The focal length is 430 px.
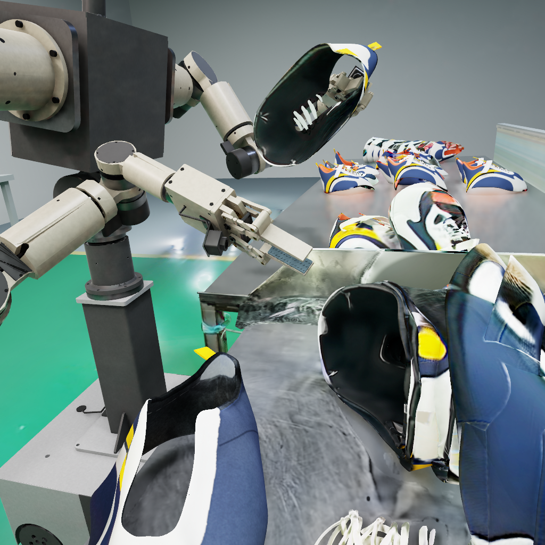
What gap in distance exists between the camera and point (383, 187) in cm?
183.4

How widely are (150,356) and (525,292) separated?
976 mm

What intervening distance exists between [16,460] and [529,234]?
1.416m

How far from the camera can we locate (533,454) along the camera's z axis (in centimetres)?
24.7

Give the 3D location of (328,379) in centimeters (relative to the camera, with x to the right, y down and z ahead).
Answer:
(6.6, 12.6, 51.0)

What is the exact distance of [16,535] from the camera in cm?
114.1

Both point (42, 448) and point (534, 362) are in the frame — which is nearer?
point (534, 362)

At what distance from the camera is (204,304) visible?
2.643ft

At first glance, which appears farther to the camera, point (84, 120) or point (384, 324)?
point (84, 120)

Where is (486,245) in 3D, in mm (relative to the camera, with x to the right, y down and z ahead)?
(182, -23, 369)

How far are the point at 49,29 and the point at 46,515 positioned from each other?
1064 millimetres

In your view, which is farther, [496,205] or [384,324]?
[496,205]

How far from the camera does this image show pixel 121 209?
2.157ft

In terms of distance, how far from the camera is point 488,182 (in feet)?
5.042

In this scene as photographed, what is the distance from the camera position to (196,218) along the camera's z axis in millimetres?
535

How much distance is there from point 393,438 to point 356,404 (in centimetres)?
6.8

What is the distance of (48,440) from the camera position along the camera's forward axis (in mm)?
1170
